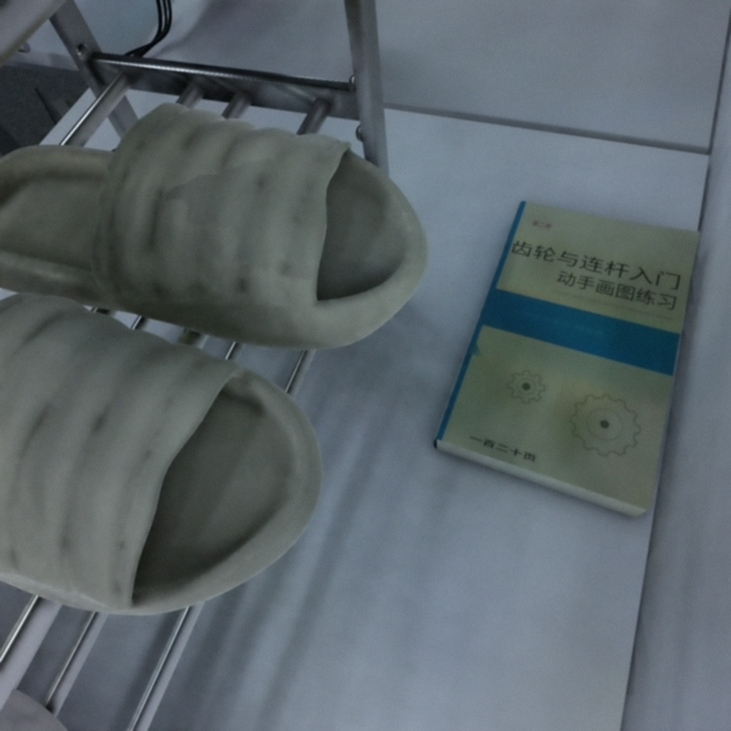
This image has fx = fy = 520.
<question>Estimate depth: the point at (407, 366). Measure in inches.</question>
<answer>I'd estimate 18.8 inches.</answer>
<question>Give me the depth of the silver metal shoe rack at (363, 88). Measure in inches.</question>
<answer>Close to 12.0 inches.</answer>
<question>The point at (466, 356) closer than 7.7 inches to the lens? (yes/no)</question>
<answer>No.</answer>
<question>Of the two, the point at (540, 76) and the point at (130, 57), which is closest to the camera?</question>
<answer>The point at (130, 57) is the nearer one.</answer>
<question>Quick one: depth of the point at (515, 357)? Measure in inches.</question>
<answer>That's 17.3 inches.</answer>
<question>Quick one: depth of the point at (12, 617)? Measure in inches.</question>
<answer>Its depth is about 16.4 inches.</answer>
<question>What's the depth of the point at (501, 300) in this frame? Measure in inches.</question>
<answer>18.3 inches, roughly.</answer>
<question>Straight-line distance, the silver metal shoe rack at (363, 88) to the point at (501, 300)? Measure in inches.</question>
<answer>About 9.0 inches, straight-line.</answer>
